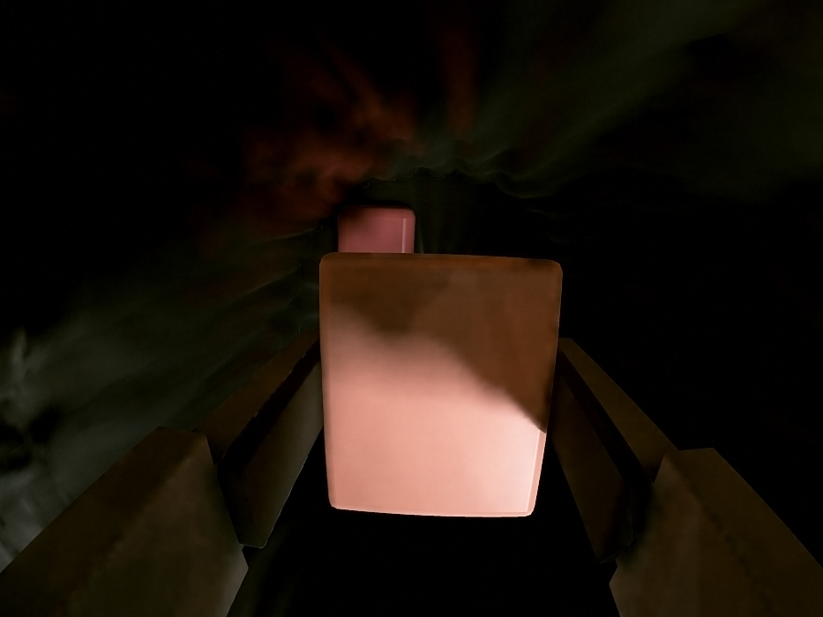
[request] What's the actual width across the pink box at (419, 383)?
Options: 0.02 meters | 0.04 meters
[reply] 0.04 meters
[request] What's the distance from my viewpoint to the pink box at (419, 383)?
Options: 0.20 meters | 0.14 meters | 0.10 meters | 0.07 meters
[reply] 0.07 meters
